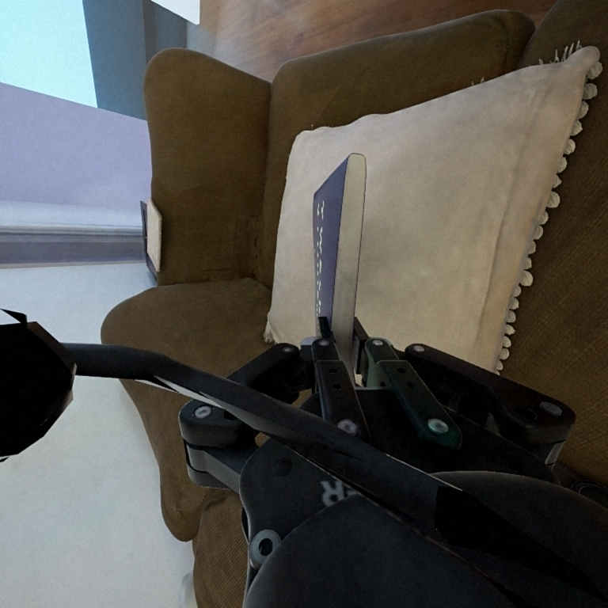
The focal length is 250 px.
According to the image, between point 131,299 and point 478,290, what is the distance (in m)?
0.826

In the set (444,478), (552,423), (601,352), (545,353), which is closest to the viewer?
(444,478)

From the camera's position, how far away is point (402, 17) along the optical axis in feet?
2.691

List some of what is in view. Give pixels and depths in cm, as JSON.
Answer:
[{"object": "purple book", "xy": [342, 241], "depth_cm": 12.6}]

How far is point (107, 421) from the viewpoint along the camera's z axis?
77.2cm

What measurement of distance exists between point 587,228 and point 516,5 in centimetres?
77.6

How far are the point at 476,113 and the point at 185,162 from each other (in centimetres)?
62.8

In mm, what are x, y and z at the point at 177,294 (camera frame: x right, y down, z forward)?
(-354, -28, 693)

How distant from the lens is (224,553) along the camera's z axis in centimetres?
36.5

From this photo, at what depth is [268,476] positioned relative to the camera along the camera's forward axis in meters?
0.062

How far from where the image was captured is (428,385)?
125mm

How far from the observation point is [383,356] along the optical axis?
11.2 cm

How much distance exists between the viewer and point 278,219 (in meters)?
0.673

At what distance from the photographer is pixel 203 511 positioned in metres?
0.426

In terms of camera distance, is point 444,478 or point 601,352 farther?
point 601,352

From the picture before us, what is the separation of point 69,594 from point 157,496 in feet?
0.610

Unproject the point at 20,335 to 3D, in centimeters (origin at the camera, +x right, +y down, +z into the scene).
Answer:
(-1.9, 0.2, 1.7)

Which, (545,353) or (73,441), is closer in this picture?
(545,353)
